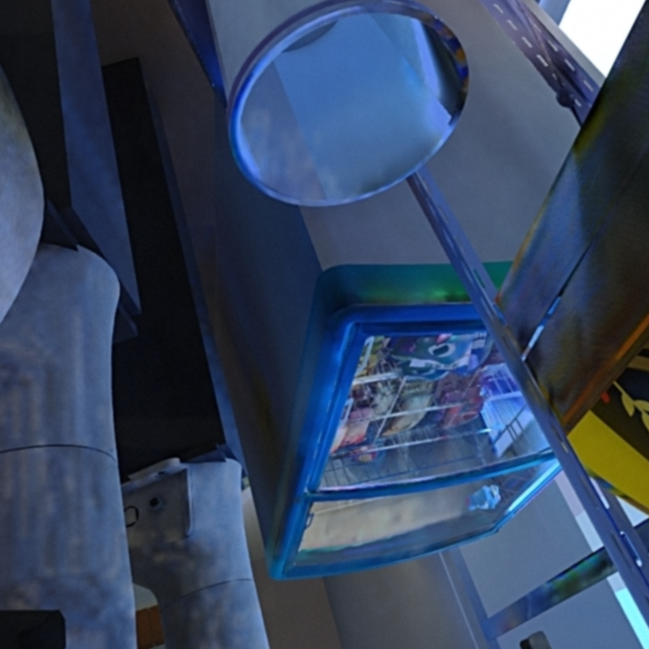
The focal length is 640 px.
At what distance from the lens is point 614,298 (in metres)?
0.47

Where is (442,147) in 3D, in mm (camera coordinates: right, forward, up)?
(176, 918, 266)

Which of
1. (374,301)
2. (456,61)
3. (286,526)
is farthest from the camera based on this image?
(286,526)

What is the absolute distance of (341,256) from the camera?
0.78m

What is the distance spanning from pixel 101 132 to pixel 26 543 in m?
0.39

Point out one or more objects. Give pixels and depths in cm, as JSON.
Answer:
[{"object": "white bucket", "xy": [313, 39], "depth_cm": 77.2}]

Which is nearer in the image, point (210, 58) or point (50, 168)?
point (50, 168)

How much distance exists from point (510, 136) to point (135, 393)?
661mm

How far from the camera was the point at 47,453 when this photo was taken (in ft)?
1.20

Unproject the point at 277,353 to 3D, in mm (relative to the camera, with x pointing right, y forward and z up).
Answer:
(-81, 1143, -44)

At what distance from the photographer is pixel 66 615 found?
13.34 inches

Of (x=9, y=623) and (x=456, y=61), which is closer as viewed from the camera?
(x=9, y=623)

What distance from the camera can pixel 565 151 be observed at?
3.113 feet

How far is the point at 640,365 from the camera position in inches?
19.14

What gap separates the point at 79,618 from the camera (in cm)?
34.4

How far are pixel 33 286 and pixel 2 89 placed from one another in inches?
7.78

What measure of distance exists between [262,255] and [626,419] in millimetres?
684

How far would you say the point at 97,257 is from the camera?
456 mm
